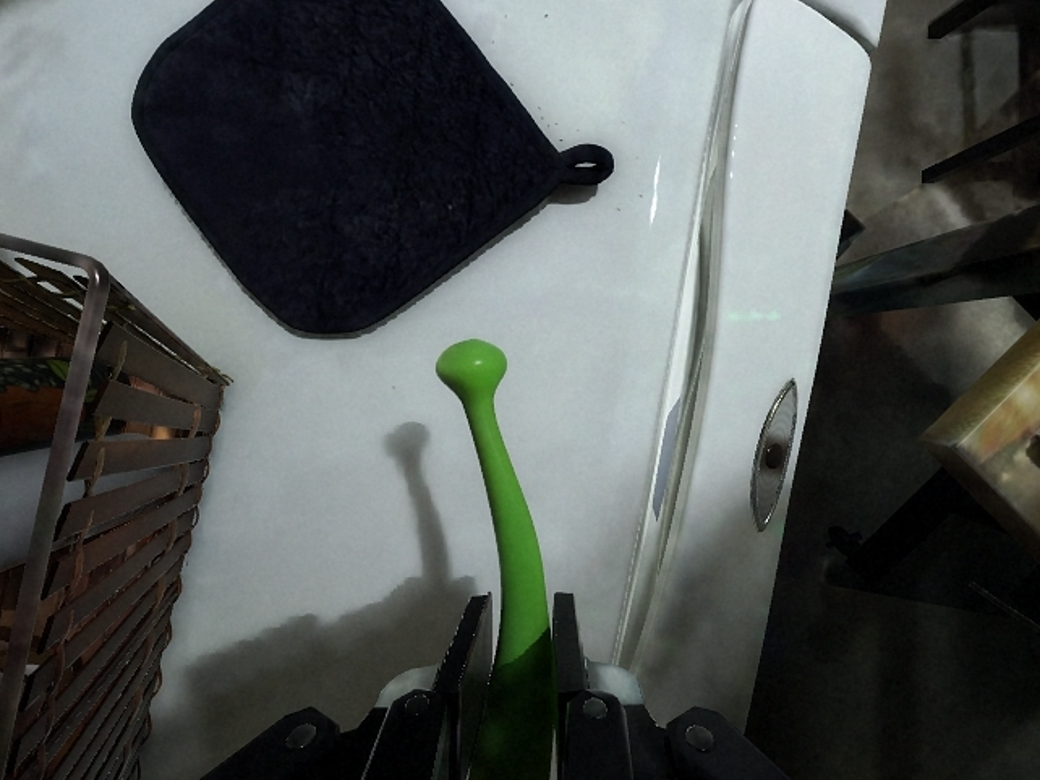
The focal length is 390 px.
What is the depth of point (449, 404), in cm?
20.3
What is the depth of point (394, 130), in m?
0.183
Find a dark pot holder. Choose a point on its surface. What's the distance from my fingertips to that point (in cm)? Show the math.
Where the fingertips would meet: pixel (522, 627), depth ≈ 11.9 cm
Dark pot holder: pixel (375, 111), depth ≈ 18.3 cm
Ahead = object depth - fingertip depth = 18.3 - 11.9 = 6.4 cm
Right of the fingertips ≈ -7.4 cm
Down from the fingertips ≈ -19.8 cm
Total distance = sqrt(ahead^2 + right^2 + down^2) = sqrt(6.4^2 + (-7.4)^2 + (-19.8)^2) = 22.1 cm
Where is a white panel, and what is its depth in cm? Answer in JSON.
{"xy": [741, 495], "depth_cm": 24.4}
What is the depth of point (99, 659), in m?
0.145
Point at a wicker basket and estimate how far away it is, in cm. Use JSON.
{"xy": [42, 750], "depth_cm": 12.5}
